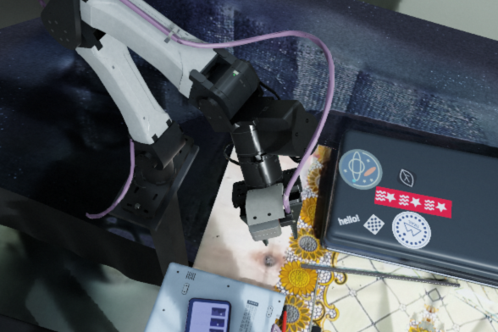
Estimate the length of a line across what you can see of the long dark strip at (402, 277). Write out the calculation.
Physical size ≈ 30.1 cm
Opposite edges: (301, 265), (460, 285)
Size in pixels = √((460 − 301)² + (285 − 265)²) = 160 px
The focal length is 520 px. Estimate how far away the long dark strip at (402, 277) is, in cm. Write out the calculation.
Depth = focal length × physical size / size in pixels = 520 × 30.1 / 160 = 97.8 cm
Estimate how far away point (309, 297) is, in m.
0.97
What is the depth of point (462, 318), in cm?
96.4
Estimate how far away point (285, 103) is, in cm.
66.0
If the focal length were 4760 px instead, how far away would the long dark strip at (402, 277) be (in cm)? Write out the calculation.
Depth = focal length × physical size / size in pixels = 4760 × 30.1 / 160 = 895.5 cm
